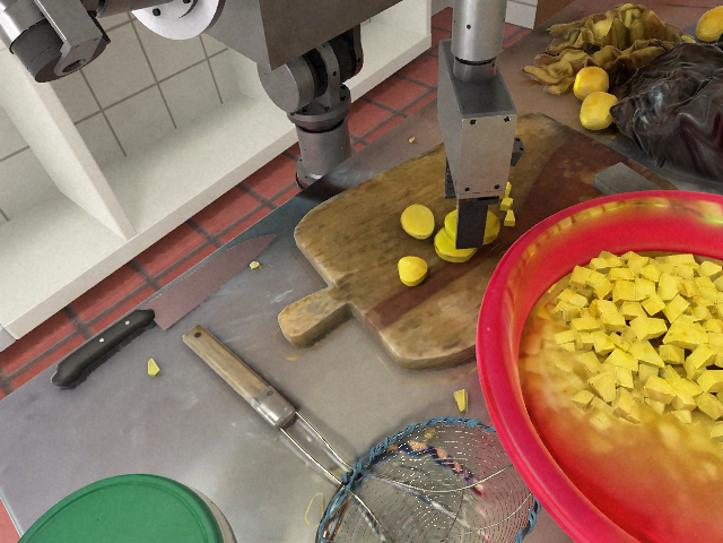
Which has the larger distance to the camera, the large kitchen knife @ x=174, y=298 or the wire skimmer @ x=241, y=381? Tell me briefly.
The large kitchen knife, I'd say.
Compute the depth of the red plastic bowl @ x=510, y=303 in camera coordinates. (Unit: cm) Tell me briefly.
It's roughly 46.2 cm from the lens.
What's the depth to point x=168, y=101, in cm? Tell me briefly.
Around 217.2 cm.
Tell me: point x=567, y=329 or point x=182, y=233, which is nearer the camera? Tell me briefly.
Point x=567, y=329 is in front.
Tell me how far into the scene point x=75, y=113 sits, measured from the camera. (Unit: cm) Tell me briefly.
Approximately 192.5 cm.
